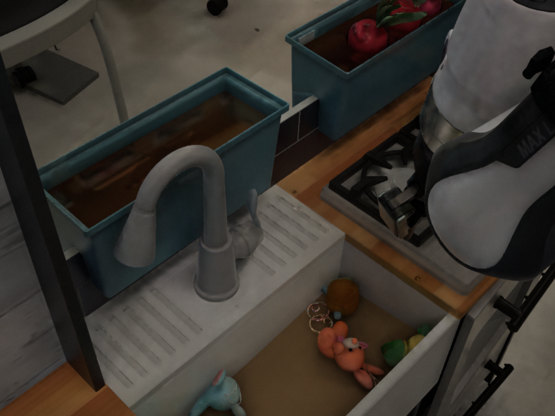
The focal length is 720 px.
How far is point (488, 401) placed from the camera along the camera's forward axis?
1350 mm

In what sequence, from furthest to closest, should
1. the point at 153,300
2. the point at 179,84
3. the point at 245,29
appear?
the point at 245,29 → the point at 179,84 → the point at 153,300

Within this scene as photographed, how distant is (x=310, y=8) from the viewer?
7.550ft

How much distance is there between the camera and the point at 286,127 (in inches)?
33.75

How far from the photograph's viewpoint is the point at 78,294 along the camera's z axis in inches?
28.81

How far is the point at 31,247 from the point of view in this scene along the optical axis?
1.942ft

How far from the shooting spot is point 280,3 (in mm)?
2318

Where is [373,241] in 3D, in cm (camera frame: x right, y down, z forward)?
(11.3, 4.0, 85.2)

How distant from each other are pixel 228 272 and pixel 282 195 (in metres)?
0.17

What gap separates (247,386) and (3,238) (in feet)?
1.19

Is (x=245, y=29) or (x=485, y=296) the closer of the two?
(x=485, y=296)

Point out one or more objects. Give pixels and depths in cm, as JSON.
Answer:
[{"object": "light blue plush toy", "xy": [226, 398], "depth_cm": 78.9}, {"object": "radish", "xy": [360, 36], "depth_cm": 86.6}, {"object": "brown toy", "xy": [341, 298], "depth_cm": 86.9}, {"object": "tap lever", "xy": [250, 197], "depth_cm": 75.2}, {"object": "tap spout", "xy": [143, 215], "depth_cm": 62.5}, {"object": "coral plush rabbit", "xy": [328, 342], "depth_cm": 82.0}]

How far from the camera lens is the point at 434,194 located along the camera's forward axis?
45.2 cm

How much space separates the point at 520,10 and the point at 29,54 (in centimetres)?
113.1

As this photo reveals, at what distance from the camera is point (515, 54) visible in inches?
18.13

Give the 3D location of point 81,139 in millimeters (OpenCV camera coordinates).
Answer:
(-498, -174, 1830)

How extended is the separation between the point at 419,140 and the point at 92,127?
1.38 m

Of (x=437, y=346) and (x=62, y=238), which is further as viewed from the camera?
(x=437, y=346)
